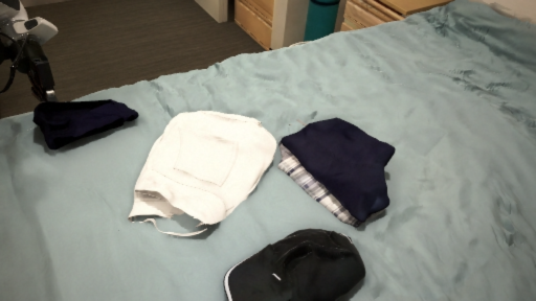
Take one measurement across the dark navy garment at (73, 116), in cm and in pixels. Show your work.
True size ≈ 19.0 cm
Edge pixels: (41, 129), (117, 101)
Size in the image = √((117 - 41)² + (129 - 101)²) = 81 px
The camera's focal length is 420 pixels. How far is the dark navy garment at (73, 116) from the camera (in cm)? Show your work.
Depth = focal length × true size / size in the image = 420 × 19.0 / 81 = 98.5 cm
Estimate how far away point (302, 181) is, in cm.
93.4
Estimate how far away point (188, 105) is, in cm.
111.4
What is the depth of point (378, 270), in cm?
80.4
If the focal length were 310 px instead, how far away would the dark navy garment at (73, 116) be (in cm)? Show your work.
Depth = focal length × true size / size in the image = 310 × 19.0 / 81 = 72.7 cm
